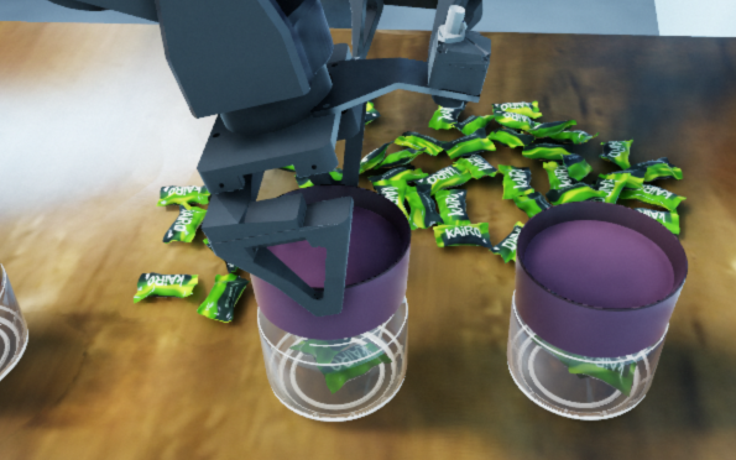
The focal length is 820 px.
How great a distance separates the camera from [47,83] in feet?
2.760

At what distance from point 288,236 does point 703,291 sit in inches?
13.63

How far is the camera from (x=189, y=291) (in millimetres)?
581

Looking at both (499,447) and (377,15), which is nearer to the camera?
(499,447)

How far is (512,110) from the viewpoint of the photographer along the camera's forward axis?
2.473ft

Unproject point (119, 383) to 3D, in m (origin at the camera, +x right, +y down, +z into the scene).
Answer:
(-0.161, 0.100, 0.528)

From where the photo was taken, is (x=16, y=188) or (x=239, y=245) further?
(x=16, y=188)

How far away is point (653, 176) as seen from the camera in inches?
26.37

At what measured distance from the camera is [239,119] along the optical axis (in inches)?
15.06

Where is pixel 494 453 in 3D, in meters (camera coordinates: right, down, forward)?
(0.074, 0.131, 0.480)

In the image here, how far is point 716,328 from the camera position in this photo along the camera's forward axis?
55.1 cm

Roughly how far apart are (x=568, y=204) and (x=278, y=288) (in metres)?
0.192

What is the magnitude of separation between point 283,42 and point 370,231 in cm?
15.8

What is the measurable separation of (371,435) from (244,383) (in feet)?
0.301

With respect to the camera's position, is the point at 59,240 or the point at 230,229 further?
the point at 59,240

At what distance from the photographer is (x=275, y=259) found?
403 mm

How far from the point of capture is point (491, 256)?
2.014 ft
